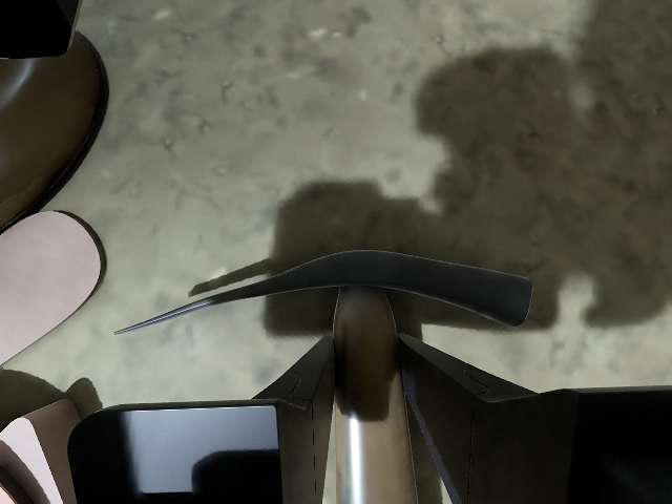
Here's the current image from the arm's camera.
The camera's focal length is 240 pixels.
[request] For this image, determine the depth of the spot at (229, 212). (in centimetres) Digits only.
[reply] 13.4
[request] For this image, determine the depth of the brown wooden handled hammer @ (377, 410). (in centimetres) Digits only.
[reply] 8.8
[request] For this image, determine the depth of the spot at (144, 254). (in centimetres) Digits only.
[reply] 13.1
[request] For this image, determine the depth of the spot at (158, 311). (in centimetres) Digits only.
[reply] 12.7
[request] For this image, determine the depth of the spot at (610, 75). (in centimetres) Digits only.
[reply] 14.8
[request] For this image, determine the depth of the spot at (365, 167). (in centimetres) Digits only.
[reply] 13.9
